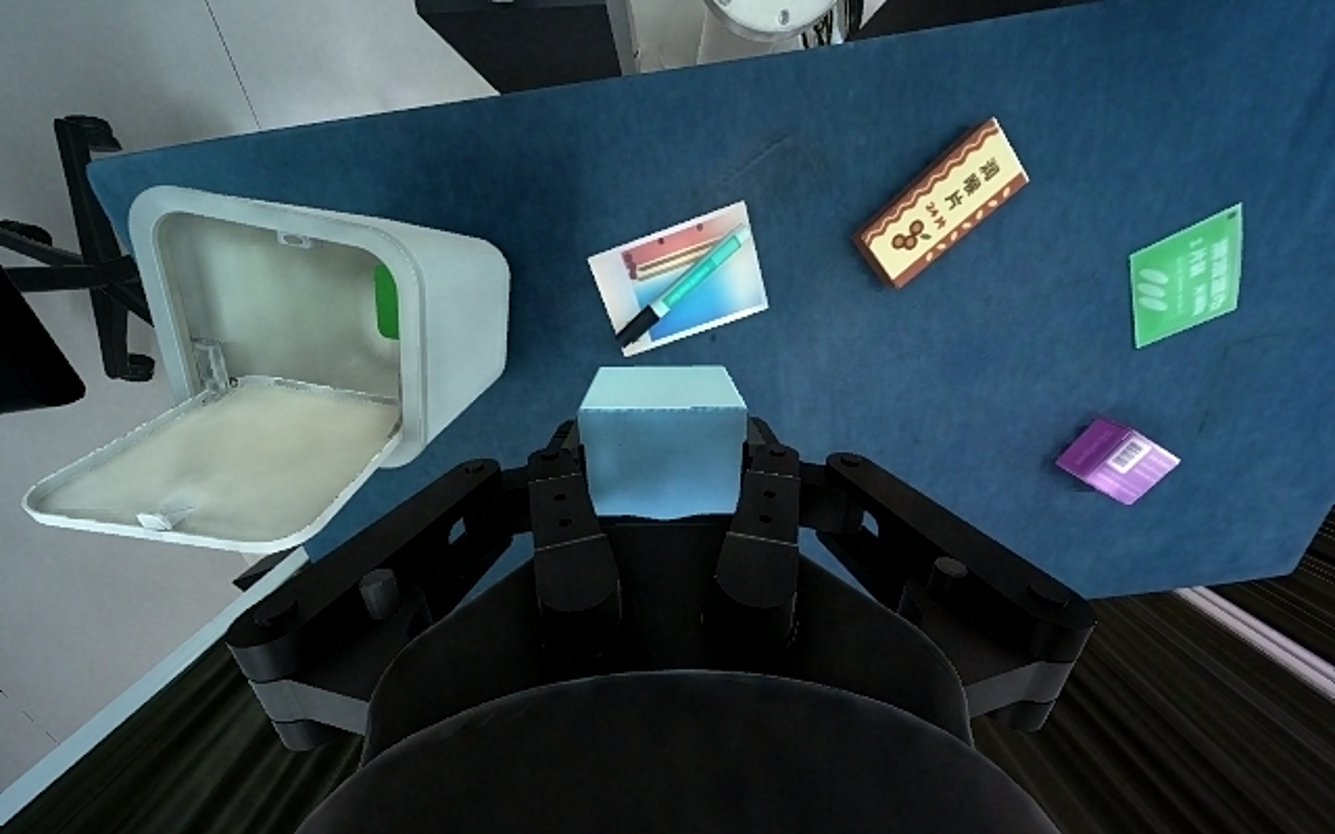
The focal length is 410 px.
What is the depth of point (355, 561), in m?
0.075
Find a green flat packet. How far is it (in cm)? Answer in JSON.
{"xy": [1206, 282], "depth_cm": 37.5}
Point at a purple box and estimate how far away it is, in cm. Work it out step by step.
Location: (1106, 457)
Edge pixels: (1099, 489), (1137, 431)
Span in pixels = √((1137 − 1099)² + (489 − 431)²) = 69 px
Real span ≈ 6.5 cm
Depth = focal length × real span / span in pixels = 410 × 6.5 / 69 = 38.6 cm
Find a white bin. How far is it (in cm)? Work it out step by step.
Location: (211, 476)
Edge pixels: (245, 552), (299, 206)
Span in pixels = √((299 − 245)² + (552 − 206)²) = 350 px
Real span ≈ 16.4 cm
Depth = focal length × real span / span in pixels = 410 × 16.4 / 350 = 19.2 cm
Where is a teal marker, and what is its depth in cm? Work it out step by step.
Location: (664, 303)
Edge pixels: (655, 310), (746, 229)
Span in pixels = √((746 − 655)² + (310 − 229)²) = 122 px
Real span ≈ 10.1 cm
Depth = focal length × real span / span in pixels = 410 × 10.1 / 122 = 33.9 cm
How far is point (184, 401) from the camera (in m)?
0.236
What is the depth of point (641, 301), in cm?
37.8
